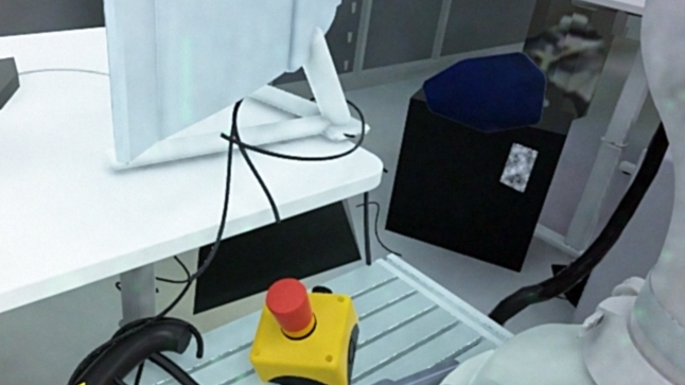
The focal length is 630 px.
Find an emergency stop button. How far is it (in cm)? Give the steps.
Pixel: (308, 356)
Edge pixels: (257, 328), (357, 346)
Size in the image = √((357 - 257)² + (346 - 328)²) = 102 px
True size ≈ 9.0 cm
Depth = focal length × true size / size in the image = 630 × 9.0 / 102 = 55.6 cm
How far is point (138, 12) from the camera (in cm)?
39.9
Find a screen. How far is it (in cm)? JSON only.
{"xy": [238, 49], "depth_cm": 51.8}
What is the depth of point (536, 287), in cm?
66.5
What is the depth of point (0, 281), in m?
0.473
